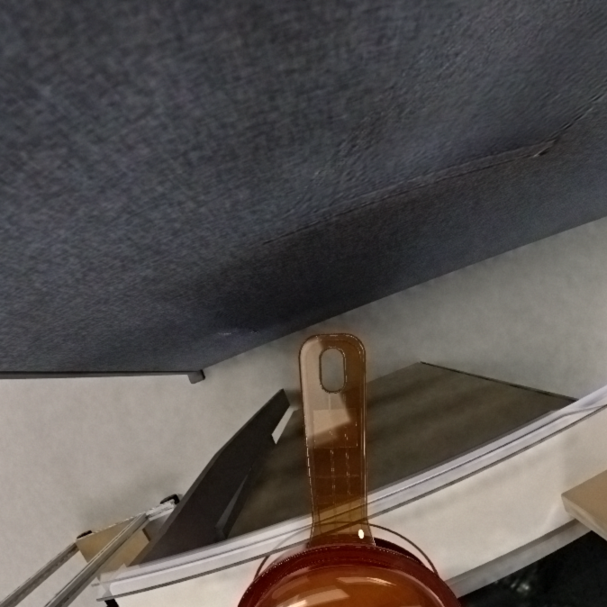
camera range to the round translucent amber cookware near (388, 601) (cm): 11.1
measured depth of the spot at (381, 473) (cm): 28.9
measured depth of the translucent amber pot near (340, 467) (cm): 13.4
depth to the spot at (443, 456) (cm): 27.0
